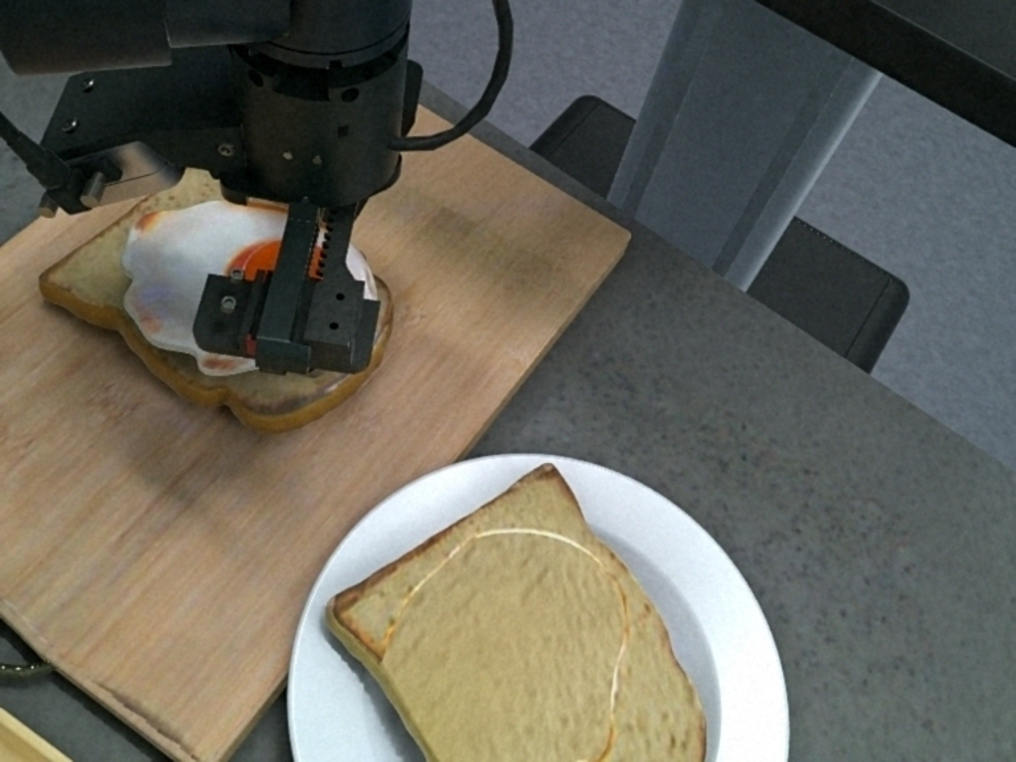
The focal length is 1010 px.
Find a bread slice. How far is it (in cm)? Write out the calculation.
Position in the image: (539, 595)
Edge pixels: (417, 743), (648, 596)
Size in the image = √((648 - 417)² + (743 - 596)²) = 274 px
Actual size ≈ 10.9 cm
Distance = focal length · actual size / size in the image = 1010 · 10.9 / 274 = 40.2 cm
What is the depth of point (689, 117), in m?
0.92
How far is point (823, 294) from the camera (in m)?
1.28
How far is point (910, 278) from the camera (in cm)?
167.4
